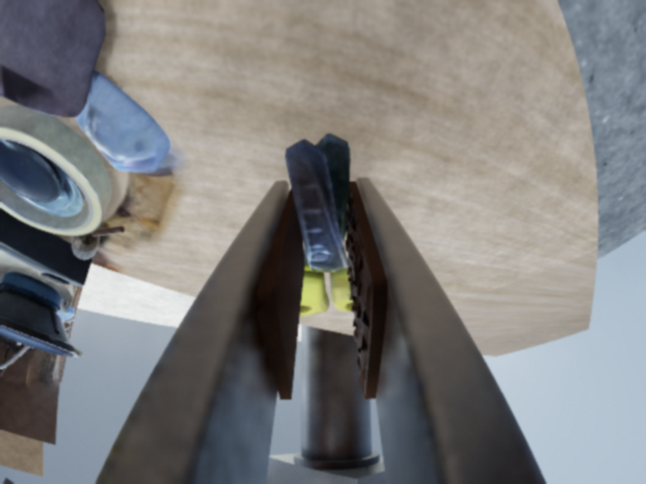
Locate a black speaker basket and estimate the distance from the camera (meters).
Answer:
[24, 309], 0.268 meters

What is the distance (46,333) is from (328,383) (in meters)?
0.46

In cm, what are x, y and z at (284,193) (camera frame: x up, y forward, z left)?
(1.2, 7.4, 0.9)

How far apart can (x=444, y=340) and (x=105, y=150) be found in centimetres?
14.8

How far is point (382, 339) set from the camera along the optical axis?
0.04 m

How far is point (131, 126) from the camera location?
107 mm

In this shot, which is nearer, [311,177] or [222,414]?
[222,414]

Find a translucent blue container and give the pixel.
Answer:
[100, 117]

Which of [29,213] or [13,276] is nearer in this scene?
[29,213]

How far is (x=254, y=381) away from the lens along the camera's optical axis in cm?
3.7

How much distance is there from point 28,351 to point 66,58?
1031 millimetres

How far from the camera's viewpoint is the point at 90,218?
0.14 meters

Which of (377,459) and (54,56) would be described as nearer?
(54,56)

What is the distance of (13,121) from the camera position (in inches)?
3.18

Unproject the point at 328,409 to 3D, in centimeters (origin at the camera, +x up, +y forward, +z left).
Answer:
(-29.3, 49.7, -1.0)

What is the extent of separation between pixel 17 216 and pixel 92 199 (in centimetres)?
8.1

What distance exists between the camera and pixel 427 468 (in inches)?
0.76

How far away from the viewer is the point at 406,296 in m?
0.04

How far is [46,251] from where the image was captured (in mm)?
168
